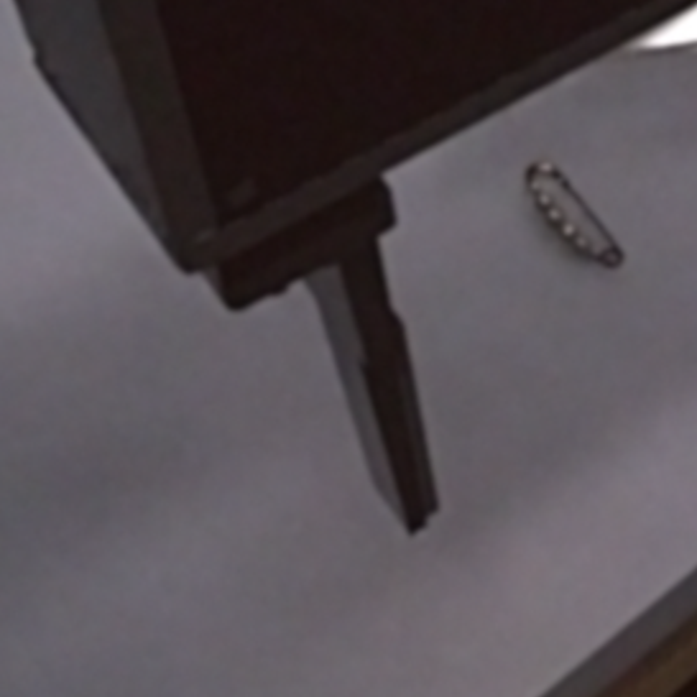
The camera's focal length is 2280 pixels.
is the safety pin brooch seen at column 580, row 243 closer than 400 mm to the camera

no

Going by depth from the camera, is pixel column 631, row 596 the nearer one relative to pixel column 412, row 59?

no

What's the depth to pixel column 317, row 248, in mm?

294 mm

